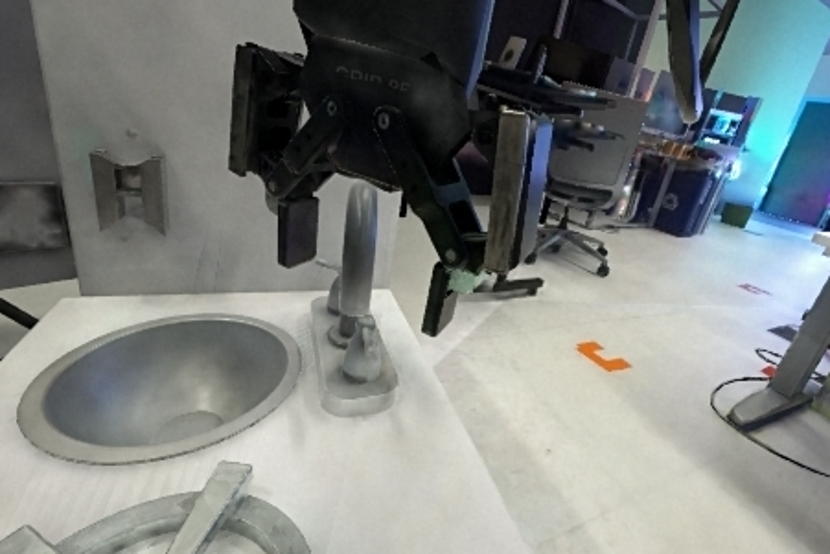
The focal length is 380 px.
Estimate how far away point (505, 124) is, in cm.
12.8
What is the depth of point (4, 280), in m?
0.47
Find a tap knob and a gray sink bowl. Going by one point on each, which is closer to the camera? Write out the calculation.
Tap knob: pixel (359, 369), depth ≈ 28.6 cm
Gray sink bowl: pixel (199, 394), depth ≈ 34.1 cm
Depths: 28.6 < 34.1
Closer: tap knob
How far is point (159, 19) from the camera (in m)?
0.30
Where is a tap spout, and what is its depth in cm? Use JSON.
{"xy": [357, 282], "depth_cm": 23.0}
